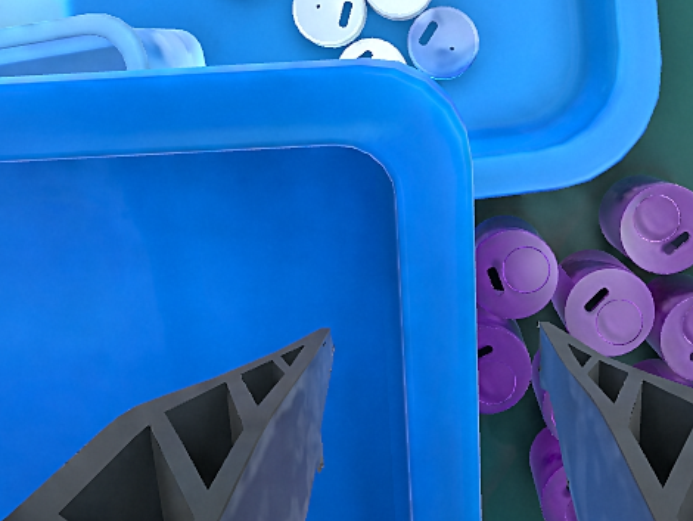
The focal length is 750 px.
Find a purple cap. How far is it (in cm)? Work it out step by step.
Location: (656, 232)
Endpoints: (634, 262), (673, 184)
Size in pixels = √((673 − 634)² + (262 − 184)²) = 87 px
Physical size ≈ 2.6 cm
Distance = focal length × physical size / size in pixels = 750 × 2.6 / 87 = 22.4 cm
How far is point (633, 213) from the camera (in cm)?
22.4
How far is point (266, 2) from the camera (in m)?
0.246
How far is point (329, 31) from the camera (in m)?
0.239
